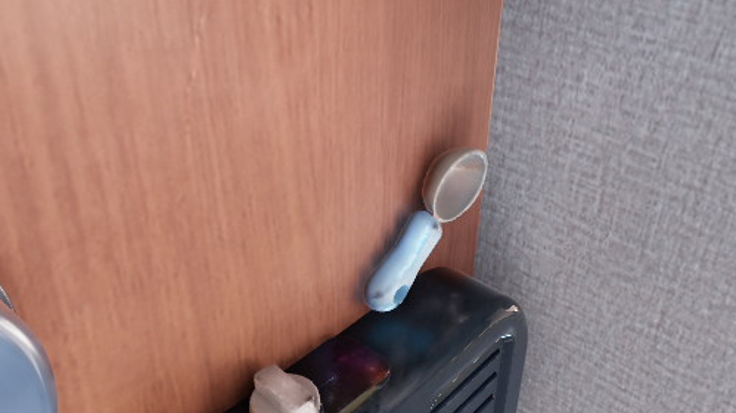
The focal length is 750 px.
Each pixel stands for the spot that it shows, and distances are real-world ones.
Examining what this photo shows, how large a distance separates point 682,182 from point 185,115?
0.708 ft

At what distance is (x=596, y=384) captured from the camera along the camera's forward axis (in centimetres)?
40.2

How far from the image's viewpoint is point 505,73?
1.207ft

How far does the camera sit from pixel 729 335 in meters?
0.338

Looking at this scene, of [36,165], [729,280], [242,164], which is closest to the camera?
[36,165]

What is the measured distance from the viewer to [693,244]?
1.095ft

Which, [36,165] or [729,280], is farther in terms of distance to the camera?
[729,280]

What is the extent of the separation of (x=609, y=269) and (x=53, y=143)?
0.267 metres

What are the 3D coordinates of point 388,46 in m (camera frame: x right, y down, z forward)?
(0.008, -0.061, 0.292)

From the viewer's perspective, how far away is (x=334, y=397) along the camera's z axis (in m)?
0.295

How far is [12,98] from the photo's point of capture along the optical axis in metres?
0.188

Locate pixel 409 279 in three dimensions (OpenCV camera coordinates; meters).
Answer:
(0.018, 0.033, 0.332)

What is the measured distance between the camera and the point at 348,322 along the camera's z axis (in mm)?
340

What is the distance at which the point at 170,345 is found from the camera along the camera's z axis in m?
0.259

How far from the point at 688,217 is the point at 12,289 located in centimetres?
27.0

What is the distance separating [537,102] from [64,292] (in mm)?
234

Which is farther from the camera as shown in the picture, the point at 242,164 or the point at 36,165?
the point at 242,164

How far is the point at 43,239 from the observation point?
8.18 inches

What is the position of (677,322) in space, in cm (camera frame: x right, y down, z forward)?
(14.7, 5.5, 35.4)

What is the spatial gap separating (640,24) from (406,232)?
131 mm

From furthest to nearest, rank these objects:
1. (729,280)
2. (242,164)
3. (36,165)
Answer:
(729,280)
(242,164)
(36,165)

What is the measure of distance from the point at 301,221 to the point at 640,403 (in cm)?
21.7
